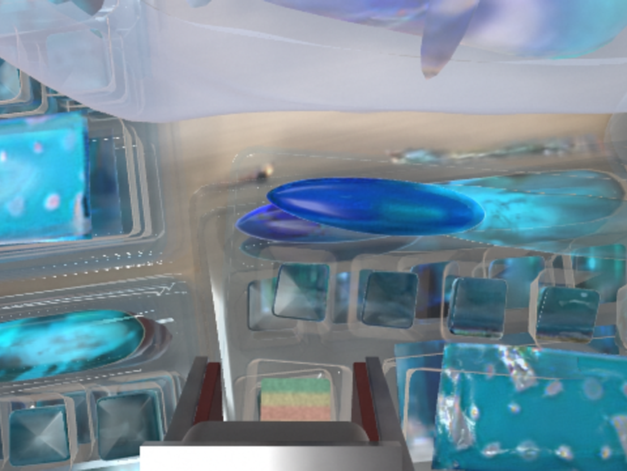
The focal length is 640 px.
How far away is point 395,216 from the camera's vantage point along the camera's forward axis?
0.619ft

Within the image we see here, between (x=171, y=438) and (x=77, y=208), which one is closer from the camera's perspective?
(x=171, y=438)

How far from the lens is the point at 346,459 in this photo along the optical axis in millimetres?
66

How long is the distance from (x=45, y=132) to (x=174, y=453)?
0.16 m

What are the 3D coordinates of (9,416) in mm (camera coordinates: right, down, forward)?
(-91, 54, 189)

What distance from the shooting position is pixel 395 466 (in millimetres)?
66

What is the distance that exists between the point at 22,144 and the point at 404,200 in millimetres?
119

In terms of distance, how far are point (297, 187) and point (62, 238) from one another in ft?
0.24

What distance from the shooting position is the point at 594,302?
197mm

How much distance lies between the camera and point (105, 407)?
0.19 m

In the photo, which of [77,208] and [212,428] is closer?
[212,428]

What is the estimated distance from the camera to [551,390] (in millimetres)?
189

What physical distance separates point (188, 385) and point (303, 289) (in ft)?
0.19

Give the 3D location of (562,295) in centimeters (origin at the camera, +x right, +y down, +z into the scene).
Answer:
(7.6, 1.8, 19.7)

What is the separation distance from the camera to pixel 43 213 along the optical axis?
0.19 meters

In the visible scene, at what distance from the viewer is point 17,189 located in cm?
19.4

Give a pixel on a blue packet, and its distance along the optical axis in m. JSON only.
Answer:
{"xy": [4, 199], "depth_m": 0.192}

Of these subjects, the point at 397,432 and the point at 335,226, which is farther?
the point at 335,226
